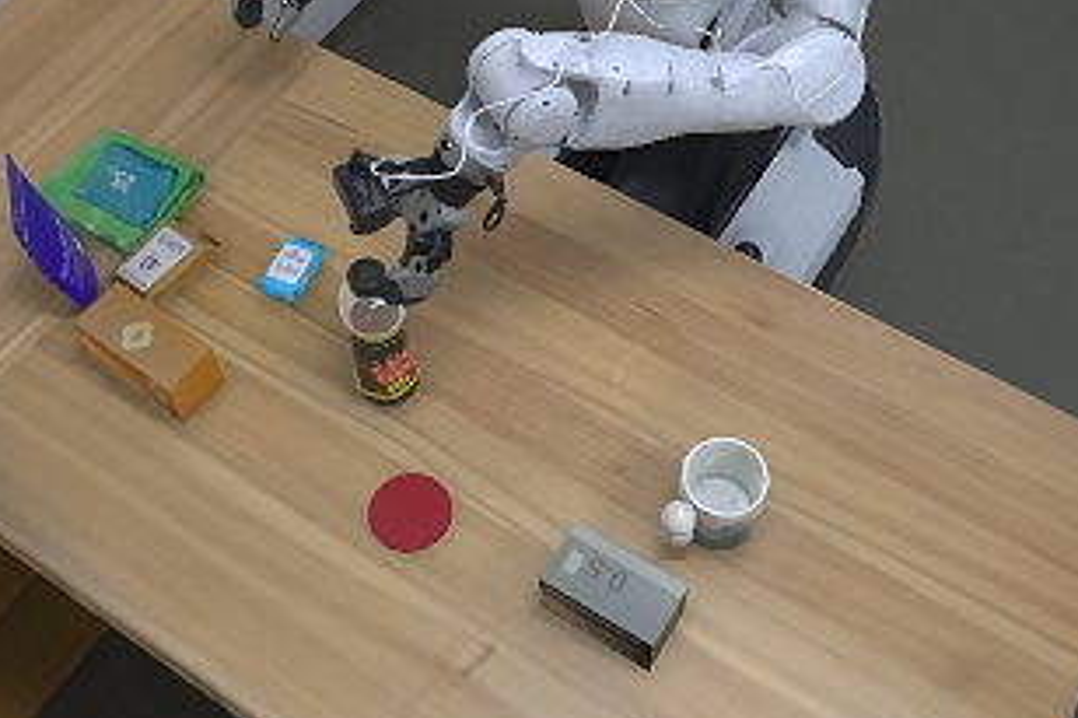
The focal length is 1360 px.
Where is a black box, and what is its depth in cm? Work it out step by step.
Location: (610, 593)
Opposite edges: (553, 558), (672, 630)
Size in pixels = √((672 − 553)² + (630 − 558)²) = 139 px
Physical size ≈ 13.7 cm
Distance from the camera = focal length × physical size / size in pixels = 1360 × 13.7 / 139 = 134.0 cm
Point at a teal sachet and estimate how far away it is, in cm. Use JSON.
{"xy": [138, 190], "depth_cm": 170.3}
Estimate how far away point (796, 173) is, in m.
2.232
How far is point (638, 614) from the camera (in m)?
1.338
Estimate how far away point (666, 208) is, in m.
2.298
